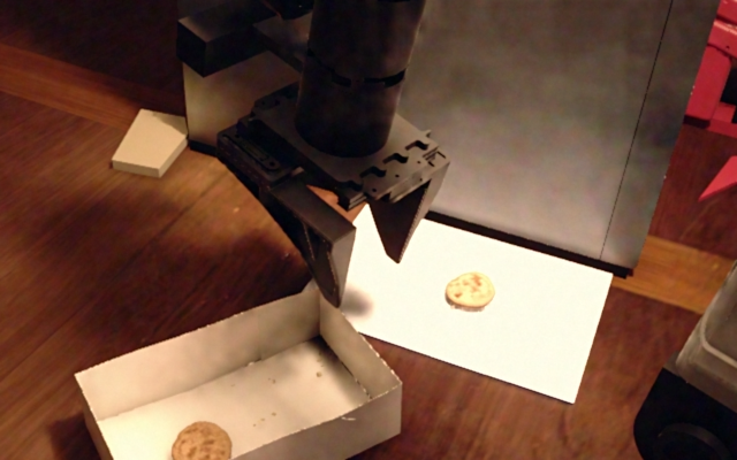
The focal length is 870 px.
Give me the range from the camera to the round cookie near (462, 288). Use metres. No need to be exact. 0.65
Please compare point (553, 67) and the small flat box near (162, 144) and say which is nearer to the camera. point (553, 67)
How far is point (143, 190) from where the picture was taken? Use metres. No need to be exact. 0.75
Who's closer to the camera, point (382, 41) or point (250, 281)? point (382, 41)
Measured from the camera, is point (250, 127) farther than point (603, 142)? No.
